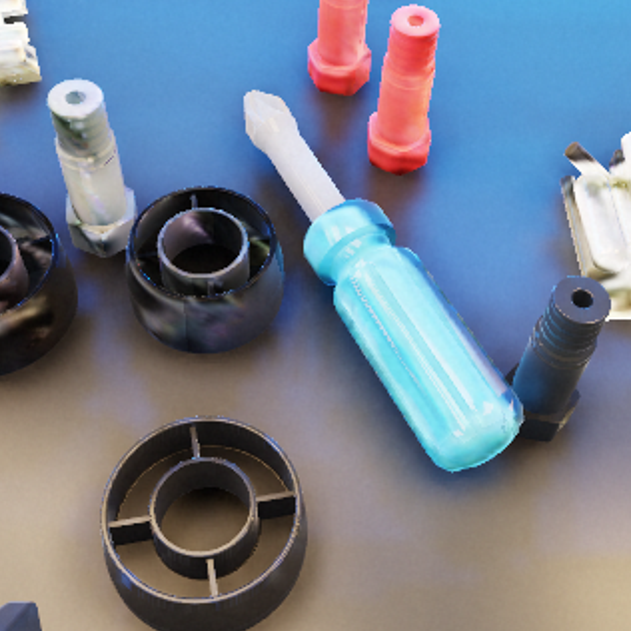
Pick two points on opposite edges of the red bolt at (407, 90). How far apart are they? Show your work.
Real span ~ 1.5 cm
Opposite edges: (379, 88), (431, 92)
Span in pixels = sqrt((431 - 379)**2 + (92 - 88)**2) = 52 px
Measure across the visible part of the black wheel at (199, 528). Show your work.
Real span ~ 4.4 cm
Opposite edges: (102, 542), (305, 513)
Span in pixels = sqrt((305 - 102)**2 + (542 - 513)**2) = 205 px
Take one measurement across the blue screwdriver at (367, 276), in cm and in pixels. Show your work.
Real span ~ 2.4 cm
Opposite edges: (333, 299), (408, 249)
Span in pixels = sqrt((408 - 333)**2 + (299 - 249)**2) = 90 px
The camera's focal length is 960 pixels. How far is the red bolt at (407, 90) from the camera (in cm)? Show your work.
Depth = focal length * real span / span in pixels = 960 * 1.5 / 52 = 27.7 cm
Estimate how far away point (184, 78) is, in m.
0.321
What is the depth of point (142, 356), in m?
0.259
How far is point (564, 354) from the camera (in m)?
0.224
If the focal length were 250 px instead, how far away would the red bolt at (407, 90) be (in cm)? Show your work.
Depth = focal length * real span / span in pixels = 250 * 1.5 / 52 = 7.2 cm
